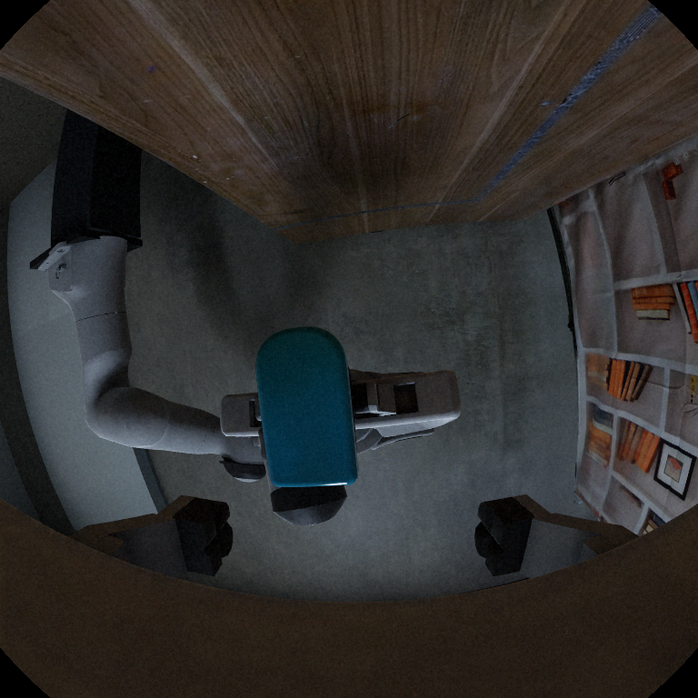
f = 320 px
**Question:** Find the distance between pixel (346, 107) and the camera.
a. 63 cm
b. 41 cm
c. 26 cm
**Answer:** c

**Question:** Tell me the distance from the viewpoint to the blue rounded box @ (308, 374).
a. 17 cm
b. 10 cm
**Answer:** a

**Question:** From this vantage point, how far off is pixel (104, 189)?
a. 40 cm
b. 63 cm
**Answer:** a

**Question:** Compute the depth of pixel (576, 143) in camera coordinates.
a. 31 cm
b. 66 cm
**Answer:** a

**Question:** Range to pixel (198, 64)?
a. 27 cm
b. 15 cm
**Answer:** b

